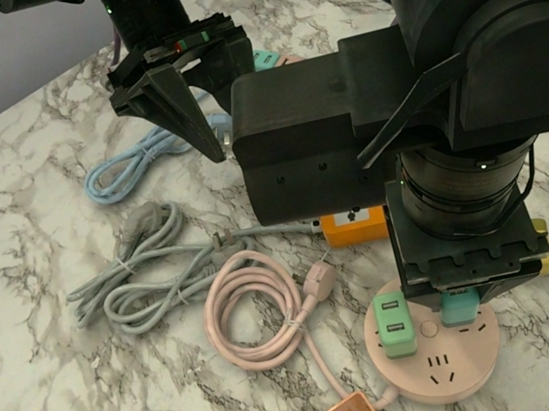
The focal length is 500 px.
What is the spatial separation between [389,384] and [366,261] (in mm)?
127

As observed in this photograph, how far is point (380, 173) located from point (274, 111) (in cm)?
5.0

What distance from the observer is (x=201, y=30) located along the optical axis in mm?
377

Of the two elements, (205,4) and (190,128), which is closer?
(190,128)

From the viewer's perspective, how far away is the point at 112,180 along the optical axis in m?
0.65

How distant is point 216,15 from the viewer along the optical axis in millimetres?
390

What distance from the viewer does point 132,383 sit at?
0.50m

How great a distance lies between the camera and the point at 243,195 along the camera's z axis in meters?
0.59

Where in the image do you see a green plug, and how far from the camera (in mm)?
[390,319], 379 mm

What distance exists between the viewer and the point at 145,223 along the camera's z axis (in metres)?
0.55

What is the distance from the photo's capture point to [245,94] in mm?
207

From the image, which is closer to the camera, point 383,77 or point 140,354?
point 383,77

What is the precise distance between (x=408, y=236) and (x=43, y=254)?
501 mm

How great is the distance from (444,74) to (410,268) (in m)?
0.17

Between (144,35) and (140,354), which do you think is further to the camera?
(140,354)

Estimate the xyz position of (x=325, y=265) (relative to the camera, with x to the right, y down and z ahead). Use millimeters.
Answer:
(48, 57, 470)

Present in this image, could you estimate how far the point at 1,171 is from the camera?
741 mm

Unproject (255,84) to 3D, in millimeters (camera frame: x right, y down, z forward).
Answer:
(-8, -51, 209)
